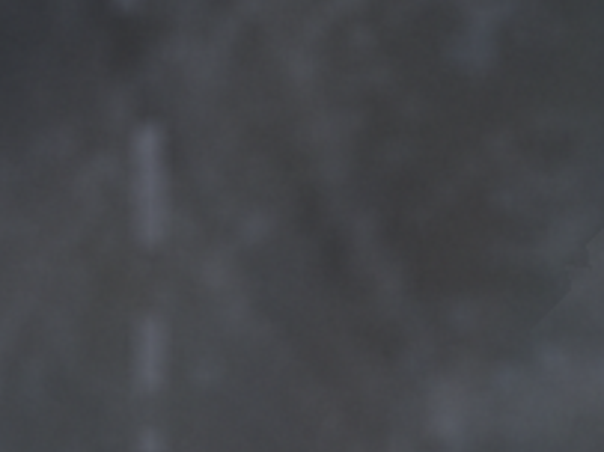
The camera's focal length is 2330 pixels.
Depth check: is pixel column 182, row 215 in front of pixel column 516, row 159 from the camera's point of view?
yes
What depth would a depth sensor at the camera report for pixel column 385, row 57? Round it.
14 inches
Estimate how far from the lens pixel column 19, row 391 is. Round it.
12 inches
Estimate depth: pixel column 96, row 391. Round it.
12 inches
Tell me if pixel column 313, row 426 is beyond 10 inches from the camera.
yes
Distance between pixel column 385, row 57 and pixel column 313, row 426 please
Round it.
2 inches
